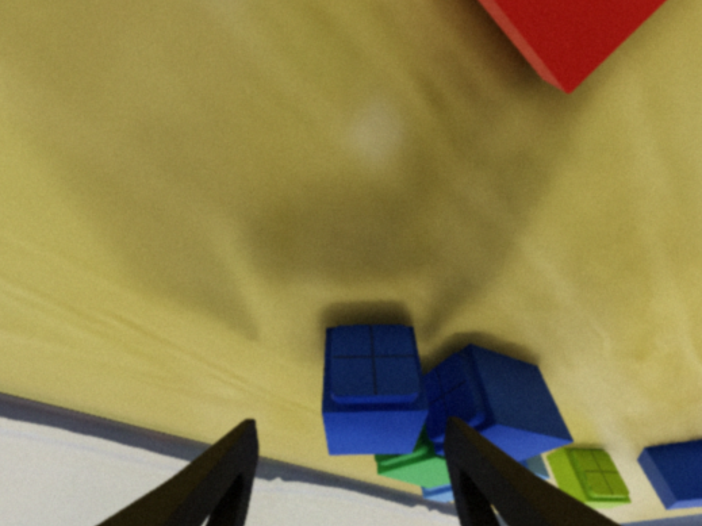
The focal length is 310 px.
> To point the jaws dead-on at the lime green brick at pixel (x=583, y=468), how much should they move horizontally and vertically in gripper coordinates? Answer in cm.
It's 14.9 cm right and 9.7 cm down in the gripper's frame.
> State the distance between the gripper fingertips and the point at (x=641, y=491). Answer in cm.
About 38.8 cm from the point at (x=641, y=491).
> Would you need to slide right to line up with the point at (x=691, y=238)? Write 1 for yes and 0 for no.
1
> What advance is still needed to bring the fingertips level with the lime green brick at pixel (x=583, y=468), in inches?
2.6 in or so.
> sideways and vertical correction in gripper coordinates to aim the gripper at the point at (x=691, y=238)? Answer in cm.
The alignment correction needed for the point at (x=691, y=238) in the end effector's frame is 9.5 cm right and 6.1 cm up.
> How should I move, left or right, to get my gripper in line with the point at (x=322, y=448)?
That's left.
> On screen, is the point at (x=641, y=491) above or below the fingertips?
The point at (x=641, y=491) appears below the fingertips in the shot.
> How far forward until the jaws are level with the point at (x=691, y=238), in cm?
Still 0.7 cm.
